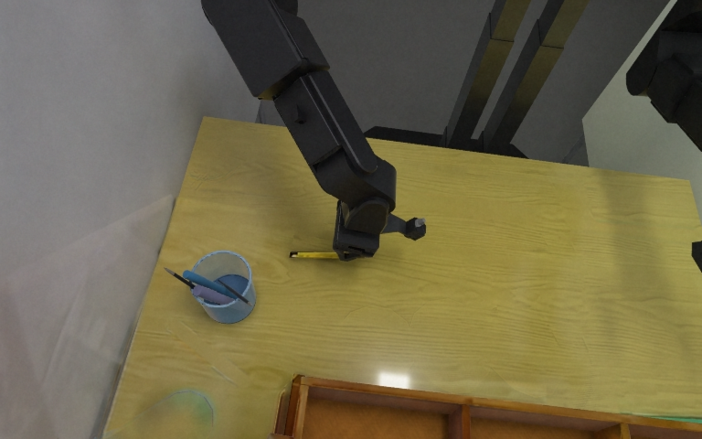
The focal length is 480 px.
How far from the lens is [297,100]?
2.054ft

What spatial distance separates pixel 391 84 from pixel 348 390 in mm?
1868

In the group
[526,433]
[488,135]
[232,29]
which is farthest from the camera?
[488,135]

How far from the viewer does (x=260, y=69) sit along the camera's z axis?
598 millimetres

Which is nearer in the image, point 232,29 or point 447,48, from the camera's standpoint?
point 232,29

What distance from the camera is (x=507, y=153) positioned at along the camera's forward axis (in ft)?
5.425

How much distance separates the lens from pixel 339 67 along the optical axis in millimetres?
2129

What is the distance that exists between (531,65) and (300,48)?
552mm

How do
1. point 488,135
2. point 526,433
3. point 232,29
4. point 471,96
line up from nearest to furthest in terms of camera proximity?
point 526,433 → point 232,29 → point 471,96 → point 488,135

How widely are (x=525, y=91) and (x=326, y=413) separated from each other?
82.3cm

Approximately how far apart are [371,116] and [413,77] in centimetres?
30.2

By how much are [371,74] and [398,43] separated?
0.242m

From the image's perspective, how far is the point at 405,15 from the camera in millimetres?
2320

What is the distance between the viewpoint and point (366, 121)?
1994mm

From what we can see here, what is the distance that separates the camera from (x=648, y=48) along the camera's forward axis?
82.2 centimetres

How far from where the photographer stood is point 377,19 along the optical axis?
229.2 cm

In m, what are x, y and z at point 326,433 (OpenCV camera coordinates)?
(-0.021, 0.182, 0.410)

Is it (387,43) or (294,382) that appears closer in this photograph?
(294,382)

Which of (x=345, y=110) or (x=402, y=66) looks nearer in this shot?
(x=345, y=110)

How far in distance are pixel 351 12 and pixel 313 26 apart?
0.687ft

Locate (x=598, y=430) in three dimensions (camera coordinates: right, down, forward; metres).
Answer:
(0.218, 0.186, 0.426)

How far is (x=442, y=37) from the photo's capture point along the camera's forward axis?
7.427 ft

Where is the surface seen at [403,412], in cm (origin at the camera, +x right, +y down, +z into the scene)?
(4.6, 16.9, 42.5)
